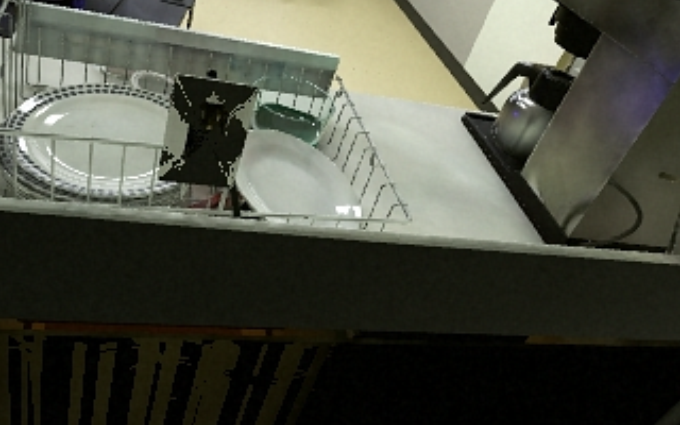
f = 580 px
- closest to lens, point (162, 292) or point (530, 173): Point (162, 292)
- the white wire dish rack near (111, 32) depth from viewpoint: 923 mm
- point (205, 134) or point (251, 79) in front: Point (205, 134)
